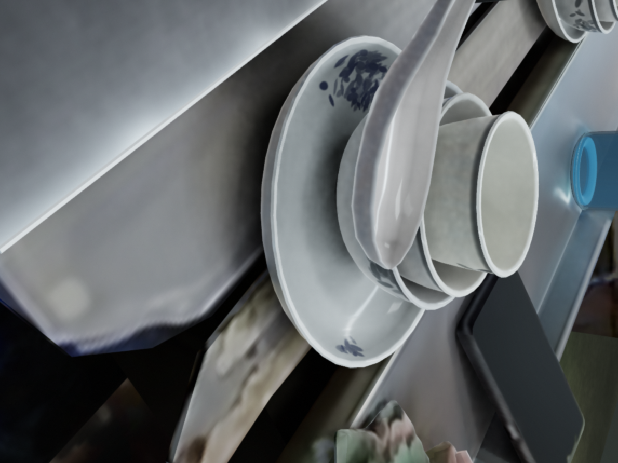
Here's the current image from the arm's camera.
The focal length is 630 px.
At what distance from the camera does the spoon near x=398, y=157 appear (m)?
0.227 meters
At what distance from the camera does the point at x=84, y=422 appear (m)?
0.449 meters
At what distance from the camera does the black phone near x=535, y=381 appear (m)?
0.419 meters
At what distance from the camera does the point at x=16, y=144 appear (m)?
0.146 meters
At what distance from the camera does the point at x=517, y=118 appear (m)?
0.281 meters
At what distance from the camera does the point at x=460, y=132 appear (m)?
0.269 meters
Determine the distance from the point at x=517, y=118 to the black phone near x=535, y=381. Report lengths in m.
0.213 meters
